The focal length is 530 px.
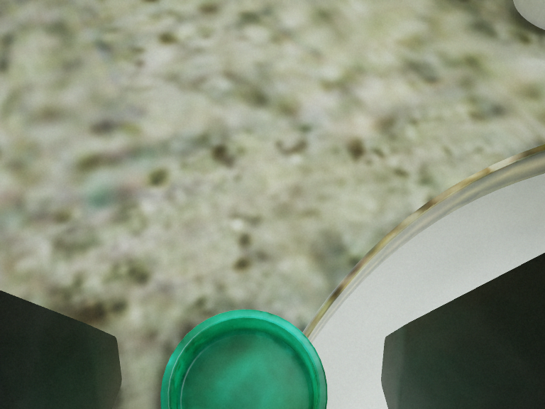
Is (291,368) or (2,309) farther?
(291,368)

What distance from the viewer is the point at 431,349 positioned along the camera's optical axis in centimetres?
7.8

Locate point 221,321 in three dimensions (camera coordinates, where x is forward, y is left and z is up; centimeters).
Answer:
(11.4, 1.1, -2.5)

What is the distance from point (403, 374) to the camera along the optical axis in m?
0.093

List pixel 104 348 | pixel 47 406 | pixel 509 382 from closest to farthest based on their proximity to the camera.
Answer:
pixel 509 382 → pixel 47 406 → pixel 104 348

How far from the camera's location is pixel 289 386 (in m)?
0.114

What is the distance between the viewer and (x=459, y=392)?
69 millimetres

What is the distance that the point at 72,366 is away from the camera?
3.36 inches

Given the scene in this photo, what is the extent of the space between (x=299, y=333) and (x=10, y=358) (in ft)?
0.197

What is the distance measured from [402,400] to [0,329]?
66mm

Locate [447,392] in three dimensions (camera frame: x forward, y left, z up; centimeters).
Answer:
(7.3, -2.4, -2.6)

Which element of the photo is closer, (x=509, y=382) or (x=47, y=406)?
(x=509, y=382)

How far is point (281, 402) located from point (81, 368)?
4.4 centimetres

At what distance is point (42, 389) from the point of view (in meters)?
0.075

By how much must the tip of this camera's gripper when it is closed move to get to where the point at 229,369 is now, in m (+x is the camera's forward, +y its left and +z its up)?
(0.006, 0.005, -0.004)

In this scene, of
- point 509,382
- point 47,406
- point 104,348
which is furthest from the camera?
point 104,348

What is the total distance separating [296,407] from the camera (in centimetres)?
11.2

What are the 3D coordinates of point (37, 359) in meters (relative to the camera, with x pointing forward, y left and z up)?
(0.074, 0.033, -0.021)

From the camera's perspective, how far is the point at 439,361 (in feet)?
0.247

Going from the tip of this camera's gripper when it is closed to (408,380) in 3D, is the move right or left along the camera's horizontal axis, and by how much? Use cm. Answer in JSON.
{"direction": "right", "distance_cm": 2.7}

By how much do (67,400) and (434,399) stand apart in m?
0.056

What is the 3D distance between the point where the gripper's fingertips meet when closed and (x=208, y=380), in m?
0.012

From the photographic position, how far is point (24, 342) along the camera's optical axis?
70 millimetres

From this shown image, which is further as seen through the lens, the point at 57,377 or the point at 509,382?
the point at 57,377

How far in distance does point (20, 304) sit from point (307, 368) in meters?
0.065

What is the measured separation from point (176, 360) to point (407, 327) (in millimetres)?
48
